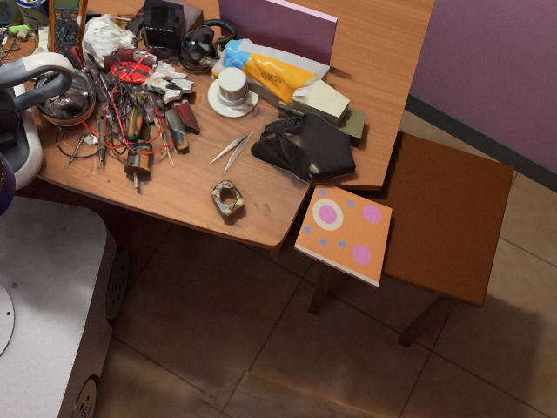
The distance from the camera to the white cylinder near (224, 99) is 4.2 feet.
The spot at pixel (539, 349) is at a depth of 6.0 feet.
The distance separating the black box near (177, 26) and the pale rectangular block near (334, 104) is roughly 1.1 feet.
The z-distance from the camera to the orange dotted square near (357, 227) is 4.0 feet.
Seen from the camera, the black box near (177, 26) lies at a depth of 4.2 feet.
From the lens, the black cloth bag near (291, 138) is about 3.9 feet away.
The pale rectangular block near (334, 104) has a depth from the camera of 4.0 feet.
